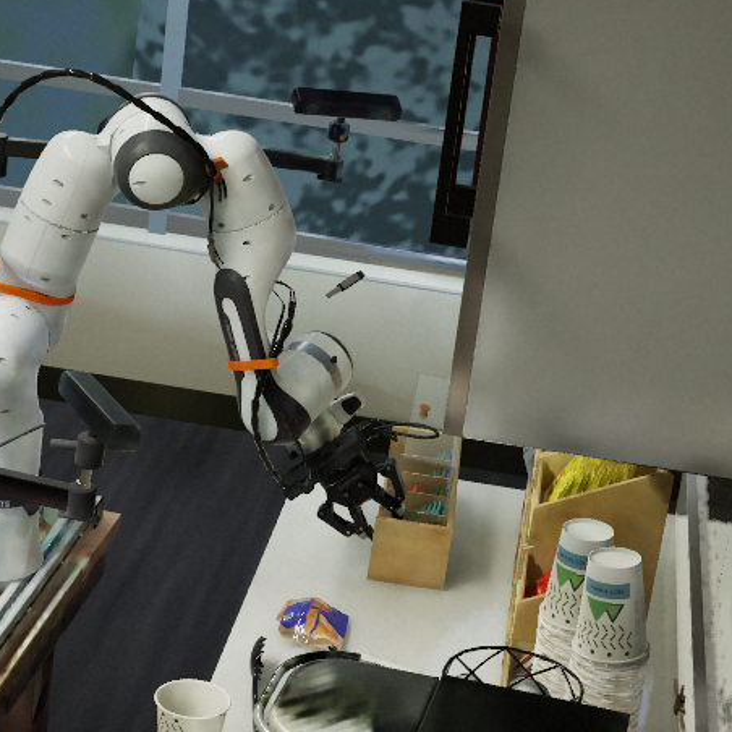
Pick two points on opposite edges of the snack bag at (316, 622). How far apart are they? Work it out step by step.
Physical size ≈ 9.4 cm
Opposite edges: (278, 613), (346, 630)
Apparent size = √((346 − 278)² + (630 − 613)²) = 70 px
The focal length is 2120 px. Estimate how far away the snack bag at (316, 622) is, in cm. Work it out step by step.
Depth = focal length × physical size ÷ apparent size = 2120 × 9.4 ÷ 70 = 284.7 cm
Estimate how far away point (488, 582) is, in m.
3.081
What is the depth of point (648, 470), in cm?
271.7
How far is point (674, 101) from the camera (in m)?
1.879
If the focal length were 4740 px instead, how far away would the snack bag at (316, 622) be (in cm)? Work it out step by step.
Depth = focal length × physical size ÷ apparent size = 4740 × 9.4 ÷ 70 = 636.5 cm
